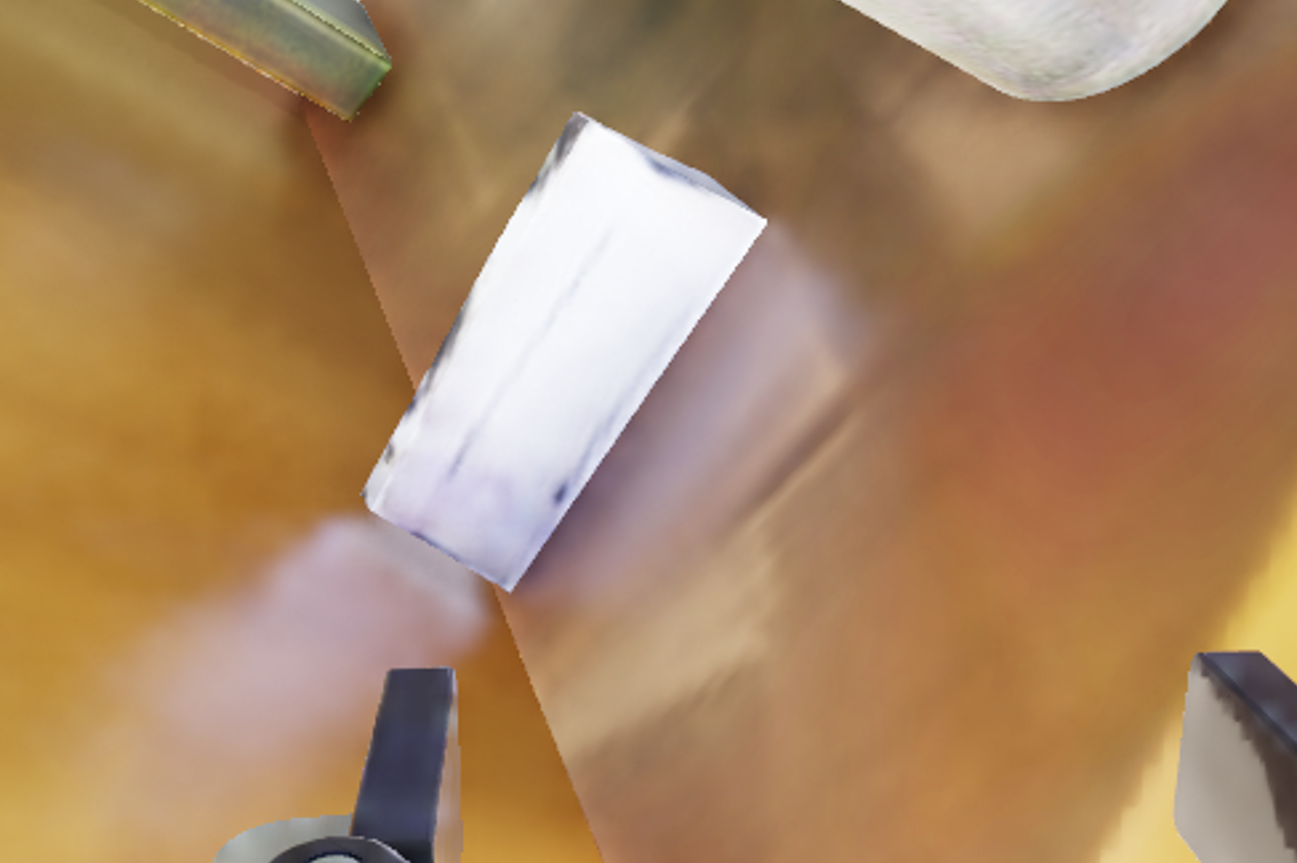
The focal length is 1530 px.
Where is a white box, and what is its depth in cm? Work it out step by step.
Location: (565, 382)
Edges: (442, 553), (674, 160)
Apparent size = √((674 - 442)² + (553 - 160)²) = 456 px
Actual size ≈ 9.0 cm
Distance = focal length × actual size / apparent size = 1530 × 9.0 / 456 = 30.2 cm
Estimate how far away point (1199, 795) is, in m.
0.160
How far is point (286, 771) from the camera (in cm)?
23.5
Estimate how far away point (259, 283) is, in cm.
35.4
